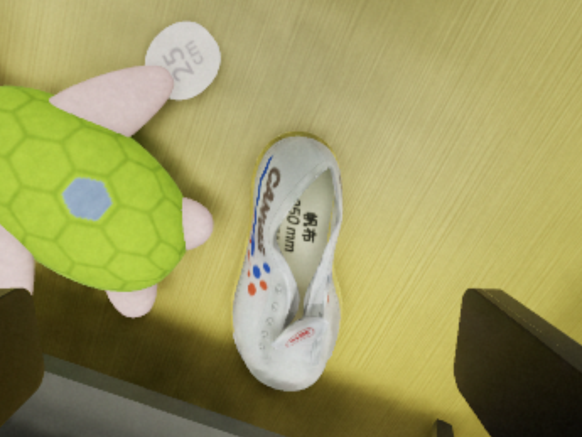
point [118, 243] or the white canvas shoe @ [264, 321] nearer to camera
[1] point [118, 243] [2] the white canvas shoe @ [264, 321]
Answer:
1
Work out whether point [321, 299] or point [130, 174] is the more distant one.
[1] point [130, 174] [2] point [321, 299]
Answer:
2
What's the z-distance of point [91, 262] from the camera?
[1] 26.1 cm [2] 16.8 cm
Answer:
1
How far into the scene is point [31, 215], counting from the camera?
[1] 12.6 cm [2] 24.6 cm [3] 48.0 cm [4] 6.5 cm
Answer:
2
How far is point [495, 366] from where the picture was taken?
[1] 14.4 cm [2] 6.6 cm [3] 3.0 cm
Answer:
2
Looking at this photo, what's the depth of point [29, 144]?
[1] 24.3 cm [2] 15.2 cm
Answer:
1
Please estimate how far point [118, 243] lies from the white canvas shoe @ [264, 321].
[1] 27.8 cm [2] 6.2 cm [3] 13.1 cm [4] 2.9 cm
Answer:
3
